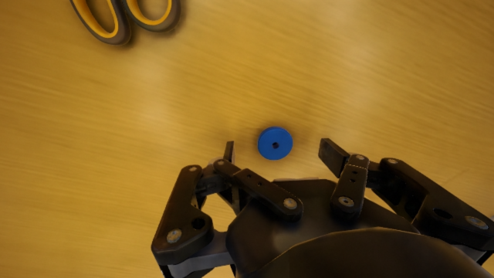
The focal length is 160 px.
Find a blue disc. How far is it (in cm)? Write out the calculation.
Pixel: (264, 137)
Edge pixels: (262, 155), (287, 130)
Span in the image = √((287 - 262)² + (155 - 130)²) = 35 px
True span ≈ 3.8 cm
Depth = focal length · true span / span in the image = 160 · 3.8 / 35 = 17.4 cm
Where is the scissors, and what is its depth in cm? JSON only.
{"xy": [159, 27], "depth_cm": 11.9}
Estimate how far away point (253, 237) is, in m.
0.06
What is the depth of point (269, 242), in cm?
6.2
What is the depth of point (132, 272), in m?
0.26
